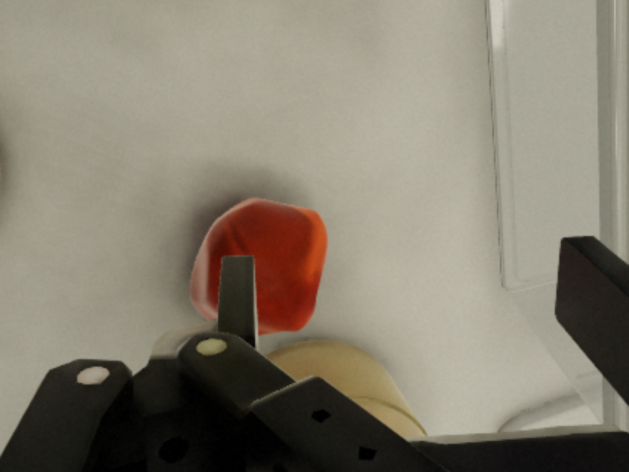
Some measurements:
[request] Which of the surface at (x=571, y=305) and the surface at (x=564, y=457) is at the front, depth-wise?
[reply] surface at (x=564, y=457)
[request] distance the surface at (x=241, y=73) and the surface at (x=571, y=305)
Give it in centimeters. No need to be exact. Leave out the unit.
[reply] 17
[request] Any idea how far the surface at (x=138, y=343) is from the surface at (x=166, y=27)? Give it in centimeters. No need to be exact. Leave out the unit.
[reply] 14
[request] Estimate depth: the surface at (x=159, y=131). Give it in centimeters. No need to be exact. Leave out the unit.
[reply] 28
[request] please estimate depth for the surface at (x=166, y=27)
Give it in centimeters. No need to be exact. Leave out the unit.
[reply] 27
